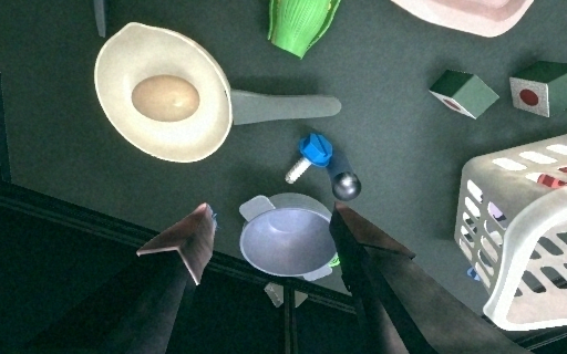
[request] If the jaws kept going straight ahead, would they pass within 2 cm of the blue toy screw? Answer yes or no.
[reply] no
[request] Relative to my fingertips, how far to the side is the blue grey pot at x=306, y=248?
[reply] right 3.6 cm
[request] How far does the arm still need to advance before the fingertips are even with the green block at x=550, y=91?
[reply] approximately 11.9 cm
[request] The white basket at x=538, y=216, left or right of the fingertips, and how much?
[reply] right 19.2 cm
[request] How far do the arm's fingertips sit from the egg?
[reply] approximately 15.6 cm
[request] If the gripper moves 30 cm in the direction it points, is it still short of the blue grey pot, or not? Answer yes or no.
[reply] no
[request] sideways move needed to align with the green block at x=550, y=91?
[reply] right 22.8 cm
